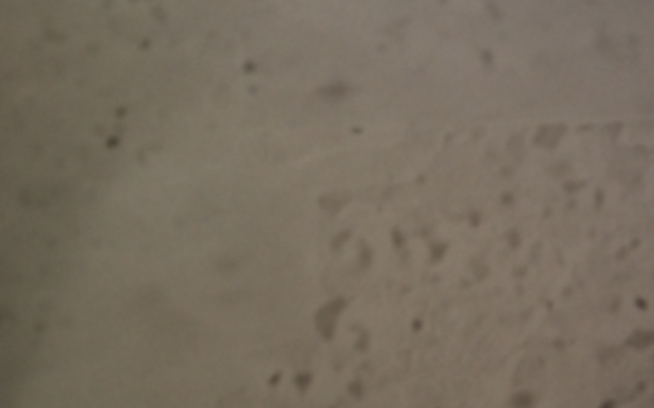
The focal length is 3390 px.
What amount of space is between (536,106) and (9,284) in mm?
74

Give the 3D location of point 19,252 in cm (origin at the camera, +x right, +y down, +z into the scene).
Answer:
(-4.1, 0.6, 44.5)

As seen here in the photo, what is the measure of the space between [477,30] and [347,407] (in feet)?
0.186

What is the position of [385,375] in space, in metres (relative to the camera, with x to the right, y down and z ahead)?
(0.008, 0.022, 0.435)

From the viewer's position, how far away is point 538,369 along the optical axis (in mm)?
434

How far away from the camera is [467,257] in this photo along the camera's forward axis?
44.1 cm

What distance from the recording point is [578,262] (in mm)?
440

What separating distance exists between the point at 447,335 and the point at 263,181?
3.3cm

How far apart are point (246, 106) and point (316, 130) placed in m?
0.010

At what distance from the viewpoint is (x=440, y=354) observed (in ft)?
1.430

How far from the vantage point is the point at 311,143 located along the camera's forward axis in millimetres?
449

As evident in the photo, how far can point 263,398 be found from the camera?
0.435 meters

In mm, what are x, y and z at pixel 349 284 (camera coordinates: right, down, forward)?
(3, 10, 441)

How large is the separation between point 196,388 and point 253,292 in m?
0.015

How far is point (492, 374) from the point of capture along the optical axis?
0.434 meters

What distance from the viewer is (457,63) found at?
453 millimetres

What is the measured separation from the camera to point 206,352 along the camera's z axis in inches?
17.23

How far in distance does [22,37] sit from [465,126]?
0.062 m
